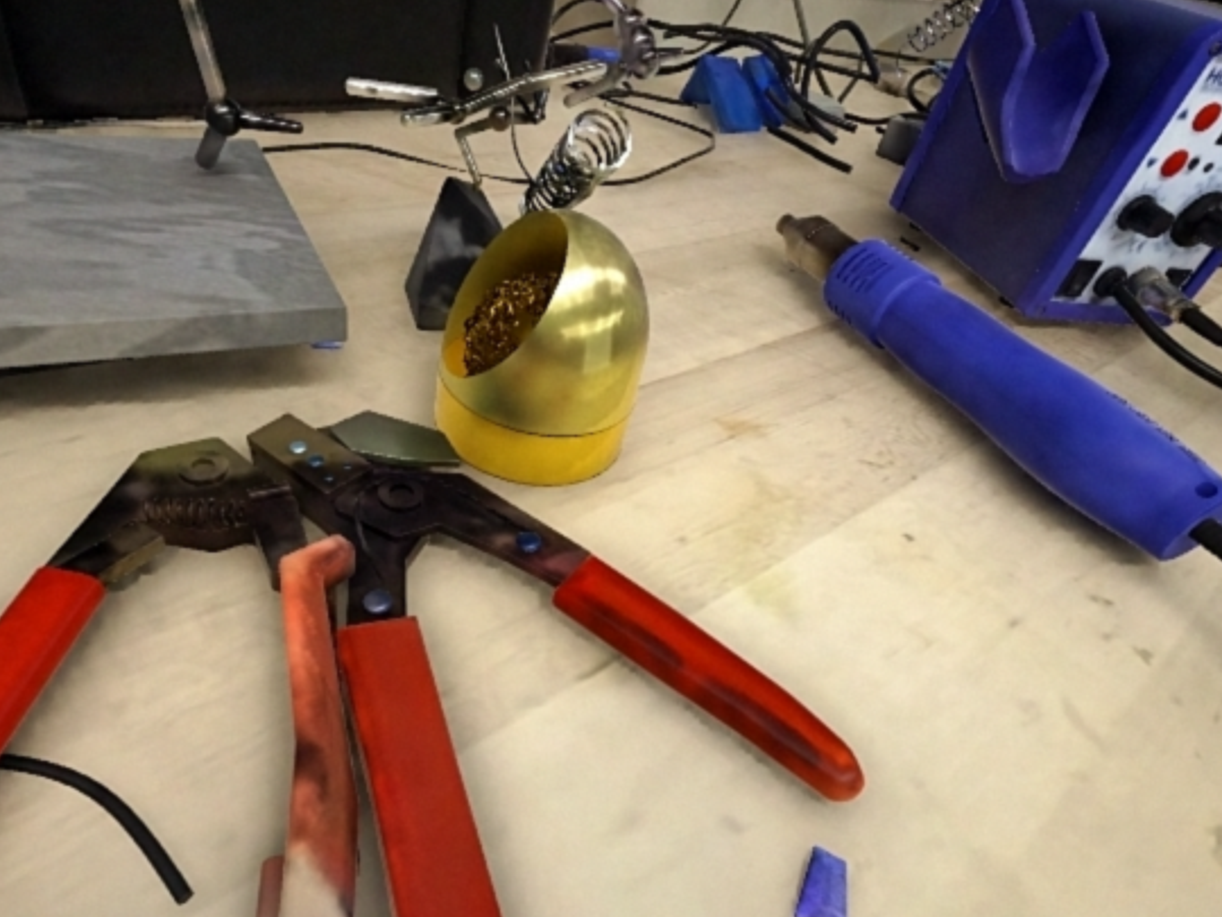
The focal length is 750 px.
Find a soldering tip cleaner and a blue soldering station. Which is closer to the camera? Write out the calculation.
Soldering tip cleaner: pixel (551, 408), depth ~ 22.0 cm
Blue soldering station: pixel (1119, 150), depth ~ 34.7 cm
Compare the depths: 22.0 < 34.7
Closer to the camera: soldering tip cleaner
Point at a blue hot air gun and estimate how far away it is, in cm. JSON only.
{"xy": [1171, 519], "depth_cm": 24.4}
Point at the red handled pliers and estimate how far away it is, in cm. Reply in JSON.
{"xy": [390, 703], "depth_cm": 16.1}
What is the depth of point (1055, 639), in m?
0.230
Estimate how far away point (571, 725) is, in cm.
18.0
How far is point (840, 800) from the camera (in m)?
0.170
